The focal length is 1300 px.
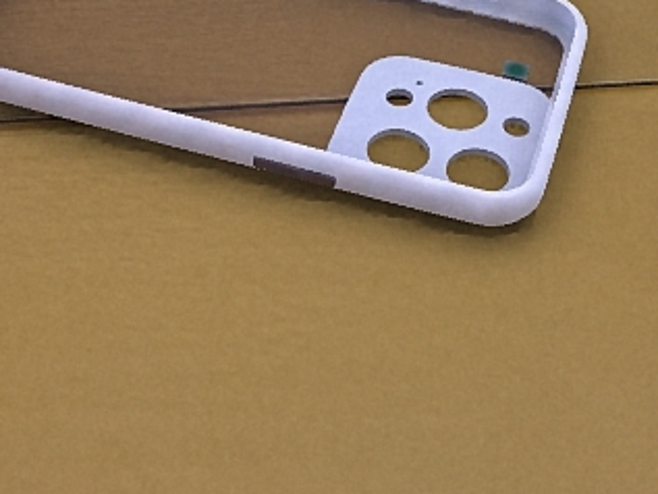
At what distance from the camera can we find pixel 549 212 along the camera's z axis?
296 mm

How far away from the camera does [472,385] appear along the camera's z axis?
10.42 inches

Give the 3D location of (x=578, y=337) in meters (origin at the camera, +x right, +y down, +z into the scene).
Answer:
(0.052, 0.019, 0.274)

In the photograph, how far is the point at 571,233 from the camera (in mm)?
292

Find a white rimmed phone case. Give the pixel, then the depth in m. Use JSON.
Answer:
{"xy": [57, 23], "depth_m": 0.327}

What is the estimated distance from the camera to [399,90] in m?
0.317

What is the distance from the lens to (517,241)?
29.0 cm

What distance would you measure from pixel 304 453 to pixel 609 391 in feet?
0.211

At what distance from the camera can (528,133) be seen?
308mm

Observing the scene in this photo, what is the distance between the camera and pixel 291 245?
0.286 metres

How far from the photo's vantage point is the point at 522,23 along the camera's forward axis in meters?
0.334

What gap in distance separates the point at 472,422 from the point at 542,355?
23 mm

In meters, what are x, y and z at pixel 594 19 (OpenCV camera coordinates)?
(0.069, -0.059, 0.340)
